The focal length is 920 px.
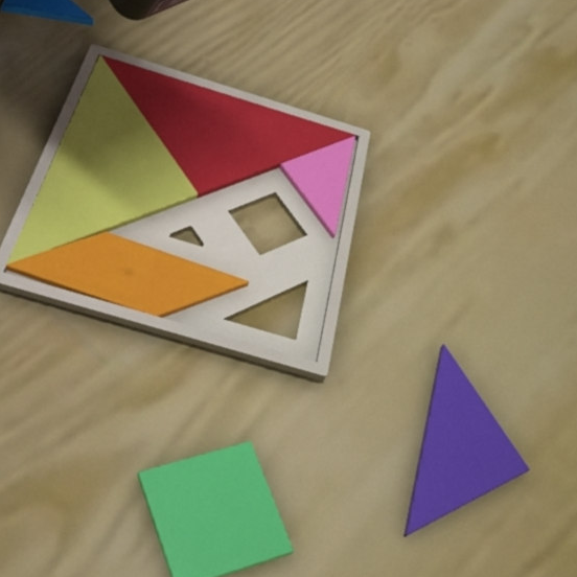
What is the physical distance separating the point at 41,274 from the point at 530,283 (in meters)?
0.200

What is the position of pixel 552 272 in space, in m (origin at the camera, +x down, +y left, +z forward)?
(-0.007, -0.112, 0.396)

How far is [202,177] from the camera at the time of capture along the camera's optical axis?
37.1cm

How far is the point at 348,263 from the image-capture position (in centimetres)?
37.3

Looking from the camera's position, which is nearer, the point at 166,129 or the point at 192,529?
the point at 192,529

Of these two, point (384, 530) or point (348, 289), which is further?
point (348, 289)

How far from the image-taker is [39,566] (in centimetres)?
28.0

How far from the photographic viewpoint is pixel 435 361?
357mm

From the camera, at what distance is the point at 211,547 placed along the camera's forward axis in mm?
293

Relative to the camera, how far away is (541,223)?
410mm

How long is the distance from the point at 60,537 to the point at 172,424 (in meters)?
0.054

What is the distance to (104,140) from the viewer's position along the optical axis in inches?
14.53

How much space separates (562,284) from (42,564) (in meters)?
0.240

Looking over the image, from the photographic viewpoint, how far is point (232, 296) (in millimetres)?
347

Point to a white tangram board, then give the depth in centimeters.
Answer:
(199,328), 33.2 centimeters

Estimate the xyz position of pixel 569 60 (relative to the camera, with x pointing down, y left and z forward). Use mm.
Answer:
(-116, -142, 477)

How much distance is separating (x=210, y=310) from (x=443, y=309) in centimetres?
9.6

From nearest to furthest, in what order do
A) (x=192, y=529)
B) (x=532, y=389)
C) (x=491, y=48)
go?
(x=192, y=529), (x=532, y=389), (x=491, y=48)
